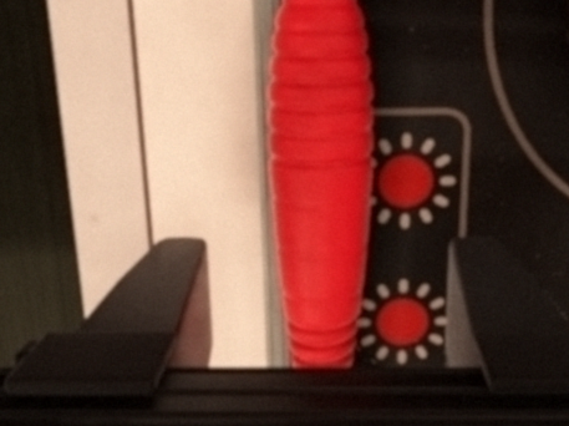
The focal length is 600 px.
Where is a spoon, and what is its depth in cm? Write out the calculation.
Location: (308, 86)
Endpoints: (268, 166), (372, 166)
Size in the image = 372 - 268 = 104 px
Real size ≈ 2.2 cm
Depth = focal length · real size / size in the image = 600 · 2.2 / 104 = 12.7 cm
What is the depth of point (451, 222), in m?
0.142
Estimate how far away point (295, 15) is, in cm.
11.6
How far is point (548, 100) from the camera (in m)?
0.136
